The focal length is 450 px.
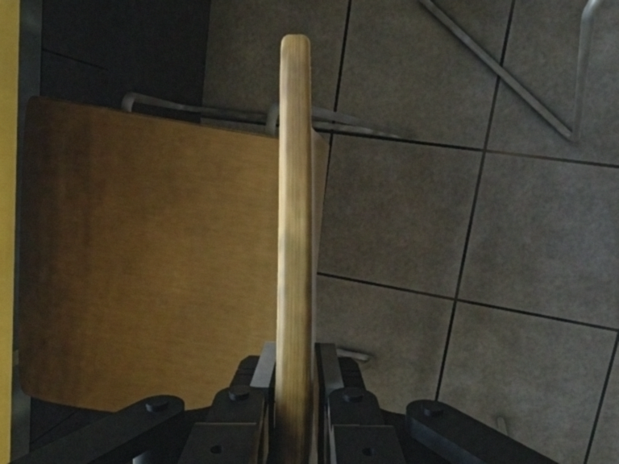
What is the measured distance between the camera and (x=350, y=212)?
0.944 metres

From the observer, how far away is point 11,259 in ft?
1.173

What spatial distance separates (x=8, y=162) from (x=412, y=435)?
358mm

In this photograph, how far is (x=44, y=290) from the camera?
0.593 meters

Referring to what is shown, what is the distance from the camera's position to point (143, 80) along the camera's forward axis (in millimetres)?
1012

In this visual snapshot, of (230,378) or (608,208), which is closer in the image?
(230,378)

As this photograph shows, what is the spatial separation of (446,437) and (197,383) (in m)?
0.537

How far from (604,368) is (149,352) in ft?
2.726

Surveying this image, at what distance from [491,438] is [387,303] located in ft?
2.861

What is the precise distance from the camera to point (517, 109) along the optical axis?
0.844 metres

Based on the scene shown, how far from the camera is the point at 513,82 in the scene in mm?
825

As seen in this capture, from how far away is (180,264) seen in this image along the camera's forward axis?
1.831 ft

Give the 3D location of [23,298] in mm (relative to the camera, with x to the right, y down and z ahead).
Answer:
(-391, 91, 620)

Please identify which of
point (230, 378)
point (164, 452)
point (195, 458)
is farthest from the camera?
point (230, 378)

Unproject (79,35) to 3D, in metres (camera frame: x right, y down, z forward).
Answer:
(-0.472, -0.405, 0.930)

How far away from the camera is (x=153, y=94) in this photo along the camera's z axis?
101.1 centimetres

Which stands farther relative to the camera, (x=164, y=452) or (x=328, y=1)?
(x=328, y=1)
